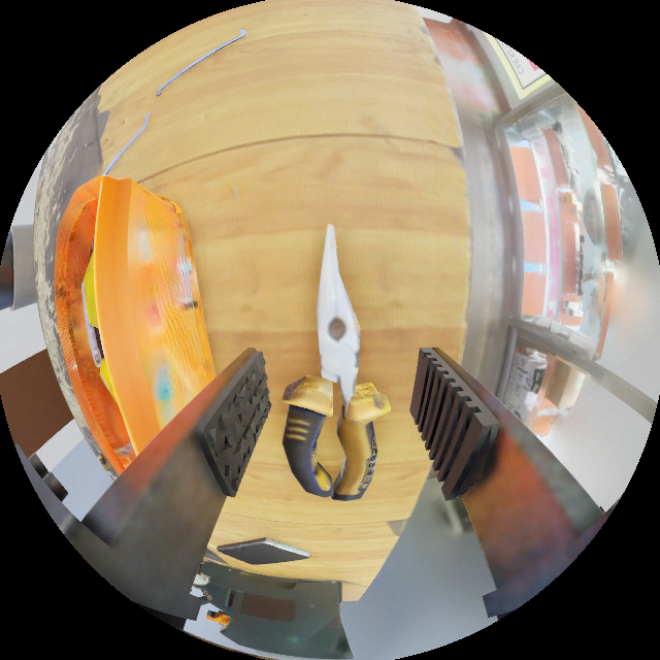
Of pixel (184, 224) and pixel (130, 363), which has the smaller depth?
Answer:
Pixel (130, 363).
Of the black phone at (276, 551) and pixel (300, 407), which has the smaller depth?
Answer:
Pixel (300, 407).
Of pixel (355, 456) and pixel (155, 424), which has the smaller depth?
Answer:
Pixel (155, 424).
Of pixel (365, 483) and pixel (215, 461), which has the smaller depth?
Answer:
Pixel (215, 461).
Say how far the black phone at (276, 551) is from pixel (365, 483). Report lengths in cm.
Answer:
20.8 centimeters.
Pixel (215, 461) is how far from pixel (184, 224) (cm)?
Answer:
11.4 centimeters.
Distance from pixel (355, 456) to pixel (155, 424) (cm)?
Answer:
10.9 centimeters.
